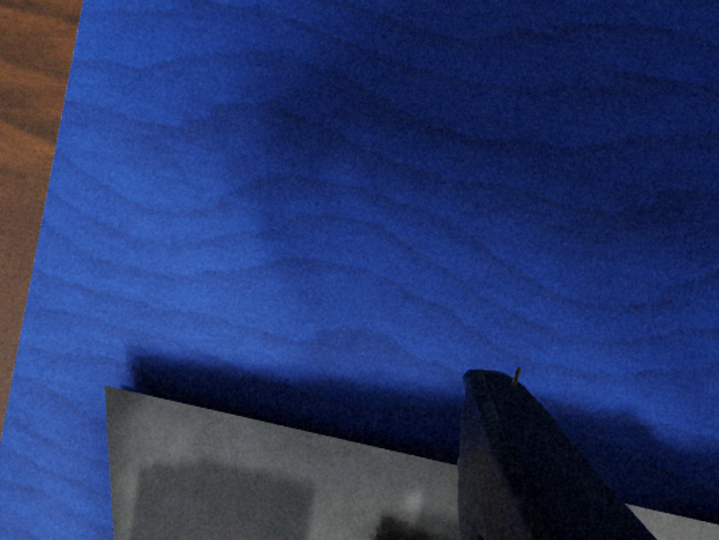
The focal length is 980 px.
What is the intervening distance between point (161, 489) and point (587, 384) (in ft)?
0.201

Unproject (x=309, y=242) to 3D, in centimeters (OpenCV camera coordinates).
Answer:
(-0.7, -0.4, 14.1)

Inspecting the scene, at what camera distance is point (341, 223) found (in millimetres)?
140

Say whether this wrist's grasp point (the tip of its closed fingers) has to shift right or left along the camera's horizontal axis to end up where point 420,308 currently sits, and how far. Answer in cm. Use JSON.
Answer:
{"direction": "right", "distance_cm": 2.2}

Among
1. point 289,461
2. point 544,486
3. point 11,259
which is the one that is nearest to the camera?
point 544,486

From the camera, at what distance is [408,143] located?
0.449 feet

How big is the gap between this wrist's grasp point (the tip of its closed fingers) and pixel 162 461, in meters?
0.049

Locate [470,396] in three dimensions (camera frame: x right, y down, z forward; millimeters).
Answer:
(10, 11, 88)

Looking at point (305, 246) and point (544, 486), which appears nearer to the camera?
point (544, 486)

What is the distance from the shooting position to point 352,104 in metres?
0.138

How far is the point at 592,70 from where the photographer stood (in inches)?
5.16

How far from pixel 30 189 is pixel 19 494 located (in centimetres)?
13.4

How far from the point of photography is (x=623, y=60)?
0.427 ft

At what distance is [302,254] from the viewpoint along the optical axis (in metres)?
0.141

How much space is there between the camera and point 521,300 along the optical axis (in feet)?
0.444

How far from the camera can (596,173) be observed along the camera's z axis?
0.434 ft

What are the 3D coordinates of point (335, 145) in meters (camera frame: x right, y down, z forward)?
(-0.003, -0.018, 0.139)

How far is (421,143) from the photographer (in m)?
0.136

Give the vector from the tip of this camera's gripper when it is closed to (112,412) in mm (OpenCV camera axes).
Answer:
(-23, 5, 48)

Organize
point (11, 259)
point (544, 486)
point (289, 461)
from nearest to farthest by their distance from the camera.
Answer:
point (544, 486) → point (289, 461) → point (11, 259)

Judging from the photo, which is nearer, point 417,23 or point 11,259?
point 417,23

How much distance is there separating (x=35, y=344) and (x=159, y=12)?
0.054m

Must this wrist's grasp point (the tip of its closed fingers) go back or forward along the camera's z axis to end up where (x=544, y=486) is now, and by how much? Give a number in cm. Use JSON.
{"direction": "back", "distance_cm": 2.4}

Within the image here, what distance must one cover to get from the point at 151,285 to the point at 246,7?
0.043 metres

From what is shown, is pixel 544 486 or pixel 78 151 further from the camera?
pixel 78 151
